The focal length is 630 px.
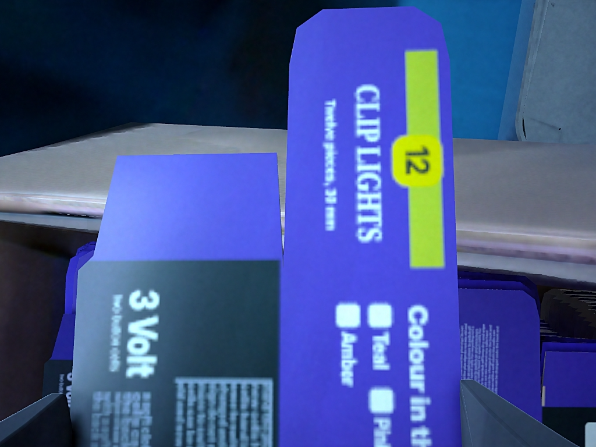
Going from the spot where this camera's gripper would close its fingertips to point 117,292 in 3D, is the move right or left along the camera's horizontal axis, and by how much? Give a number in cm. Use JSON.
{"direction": "left", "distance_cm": 3.0}

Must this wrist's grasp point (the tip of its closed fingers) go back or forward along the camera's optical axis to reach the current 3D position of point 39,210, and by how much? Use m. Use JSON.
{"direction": "forward", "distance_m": 0.104}

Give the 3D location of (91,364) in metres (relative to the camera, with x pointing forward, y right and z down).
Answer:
(0.125, -0.041, 0.028)

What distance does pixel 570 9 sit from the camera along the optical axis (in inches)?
24.00

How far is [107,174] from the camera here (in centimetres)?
26.7

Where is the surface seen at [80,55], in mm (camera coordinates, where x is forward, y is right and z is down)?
(1000, -347, -269)

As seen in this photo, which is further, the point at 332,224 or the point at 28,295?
the point at 28,295

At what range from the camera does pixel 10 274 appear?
31.6 centimetres

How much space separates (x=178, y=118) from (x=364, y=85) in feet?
2.82

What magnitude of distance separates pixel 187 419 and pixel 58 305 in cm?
26.5

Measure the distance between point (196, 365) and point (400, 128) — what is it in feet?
0.20

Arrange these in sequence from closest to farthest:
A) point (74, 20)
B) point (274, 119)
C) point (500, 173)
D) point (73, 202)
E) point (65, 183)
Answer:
point (73, 202) < point (65, 183) < point (500, 173) < point (274, 119) < point (74, 20)

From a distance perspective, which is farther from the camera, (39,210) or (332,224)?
(39,210)

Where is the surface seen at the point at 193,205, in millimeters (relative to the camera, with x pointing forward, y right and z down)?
(128, -21, -4)

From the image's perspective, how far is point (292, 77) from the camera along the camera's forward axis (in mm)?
131

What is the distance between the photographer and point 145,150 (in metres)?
0.33

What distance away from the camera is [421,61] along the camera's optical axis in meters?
0.13

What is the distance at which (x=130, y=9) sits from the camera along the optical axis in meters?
0.99

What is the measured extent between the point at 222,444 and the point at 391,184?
0.198 feet

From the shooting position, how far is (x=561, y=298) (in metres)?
0.44

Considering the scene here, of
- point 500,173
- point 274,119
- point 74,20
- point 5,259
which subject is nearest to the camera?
point 500,173

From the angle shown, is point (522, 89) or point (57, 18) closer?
point (522, 89)

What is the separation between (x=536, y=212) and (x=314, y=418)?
133mm

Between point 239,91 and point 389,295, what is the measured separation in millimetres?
851

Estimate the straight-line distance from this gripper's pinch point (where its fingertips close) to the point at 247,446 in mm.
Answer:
7

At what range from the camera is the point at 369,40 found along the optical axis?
13.0 cm

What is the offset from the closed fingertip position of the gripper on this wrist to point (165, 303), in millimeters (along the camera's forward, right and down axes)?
(3, -20, -21)
